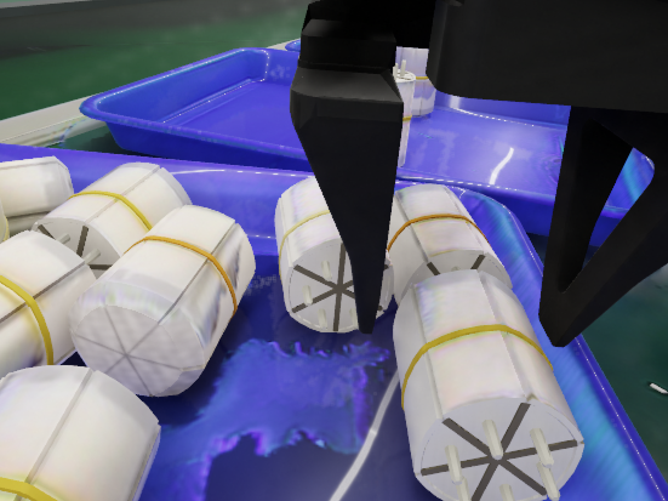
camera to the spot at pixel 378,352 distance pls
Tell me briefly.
Somewhere near 19.3 cm.
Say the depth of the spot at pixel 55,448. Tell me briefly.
Somewhere near 10.5 cm.
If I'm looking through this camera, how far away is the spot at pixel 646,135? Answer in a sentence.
Its depth is about 11.9 cm.
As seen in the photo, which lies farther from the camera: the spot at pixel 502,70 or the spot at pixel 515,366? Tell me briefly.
The spot at pixel 515,366.
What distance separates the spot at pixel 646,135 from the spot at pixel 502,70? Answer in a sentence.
They're about 5.0 cm apart.
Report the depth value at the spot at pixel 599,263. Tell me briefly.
Roughly 13.3 cm.
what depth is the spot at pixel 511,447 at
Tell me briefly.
13.2 cm or so.
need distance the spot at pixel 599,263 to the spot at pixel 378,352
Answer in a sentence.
I get 8.3 cm.
